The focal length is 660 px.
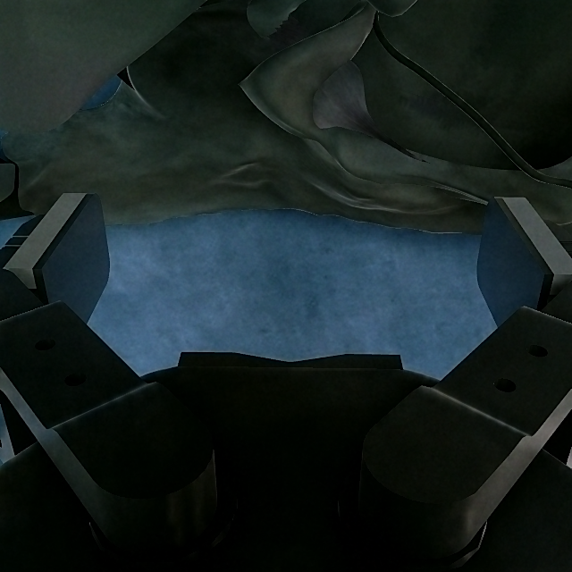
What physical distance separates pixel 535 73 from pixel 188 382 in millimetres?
178

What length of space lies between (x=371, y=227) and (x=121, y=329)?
102 mm

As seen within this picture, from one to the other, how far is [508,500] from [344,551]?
1.9 cm

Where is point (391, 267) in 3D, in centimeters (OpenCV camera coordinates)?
(3.8, -0.7, 23.7)

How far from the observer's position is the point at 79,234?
0.432 feet

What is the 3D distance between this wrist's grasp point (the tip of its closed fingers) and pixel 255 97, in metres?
0.047

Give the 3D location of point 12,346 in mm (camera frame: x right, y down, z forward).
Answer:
(-34, 8, 83)

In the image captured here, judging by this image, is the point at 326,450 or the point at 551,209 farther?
the point at 551,209

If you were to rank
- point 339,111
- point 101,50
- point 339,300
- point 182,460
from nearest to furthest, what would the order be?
point 182,460
point 101,50
point 339,111
point 339,300

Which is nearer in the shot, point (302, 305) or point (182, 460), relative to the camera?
point (182, 460)

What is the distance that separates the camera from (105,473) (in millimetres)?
61

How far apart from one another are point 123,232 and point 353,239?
0.275ft

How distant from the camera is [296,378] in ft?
0.285

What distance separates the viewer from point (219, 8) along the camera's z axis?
199 millimetres

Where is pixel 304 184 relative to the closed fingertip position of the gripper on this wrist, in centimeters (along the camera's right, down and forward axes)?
(0.4, -1.8, 5.6)

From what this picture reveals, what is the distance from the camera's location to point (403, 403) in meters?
0.070

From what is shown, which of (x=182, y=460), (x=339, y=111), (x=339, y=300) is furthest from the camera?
(x=339, y=300)

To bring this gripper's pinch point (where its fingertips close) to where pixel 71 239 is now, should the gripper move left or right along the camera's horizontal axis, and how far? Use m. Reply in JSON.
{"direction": "left", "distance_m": 0.043}

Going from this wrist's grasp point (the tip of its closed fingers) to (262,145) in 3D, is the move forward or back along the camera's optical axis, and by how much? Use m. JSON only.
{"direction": "forward", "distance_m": 0.044}

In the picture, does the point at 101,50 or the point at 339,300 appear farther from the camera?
the point at 339,300

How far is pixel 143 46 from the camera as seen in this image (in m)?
0.124

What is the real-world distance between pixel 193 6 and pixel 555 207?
4.62 inches

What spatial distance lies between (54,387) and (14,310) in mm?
28

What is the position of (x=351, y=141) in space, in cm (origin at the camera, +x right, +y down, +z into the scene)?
(1.9, -4.1, 18.7)

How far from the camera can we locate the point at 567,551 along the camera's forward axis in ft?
0.210

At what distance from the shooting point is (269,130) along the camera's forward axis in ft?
0.647

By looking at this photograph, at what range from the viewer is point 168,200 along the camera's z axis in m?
0.228
